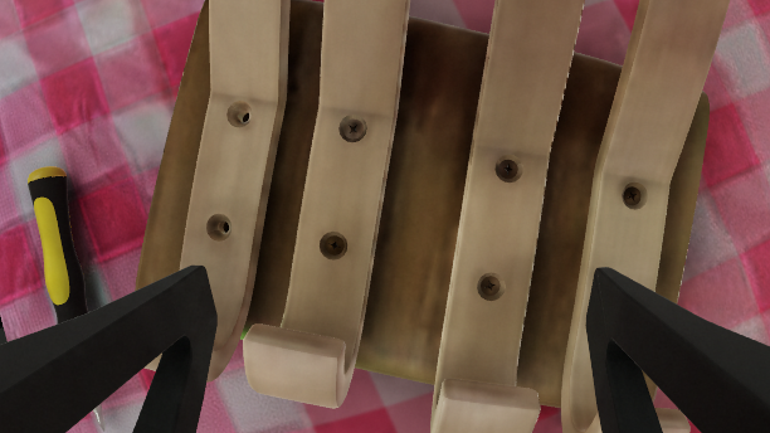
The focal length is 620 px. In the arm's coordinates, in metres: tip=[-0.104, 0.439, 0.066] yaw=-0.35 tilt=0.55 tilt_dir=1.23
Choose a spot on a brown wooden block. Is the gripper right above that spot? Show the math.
Brown wooden block: pixel (448, 207)
Where the gripper would land: (412, 265)
Gap right in the picture ~ 0.012 m
Gap up in the picture ~ 0.019 m
Picture right, in the arm's axes = (cos(yaw), sin(yaw)) = (cos(-0.35), sin(-0.35)) = (0.939, -0.343)
Picture up, in the arm's axes = (-sin(yaw), cos(yaw)) = (0.343, 0.939)
Move = gap right * picture right + gap up * picture up = 0.012 * (0.939, -0.343) + 0.019 * (0.343, 0.939) = (0.018, 0.014) m
Goal = tip + move = (-0.104, 0.439) + (0.018, 0.014) = (-0.086, 0.453) m
Distance to move = sqrt(0.018**2 + 0.014**2) = 0.023 m
Lined up (within 0.02 m)? 0.023 >= 0.02, so no
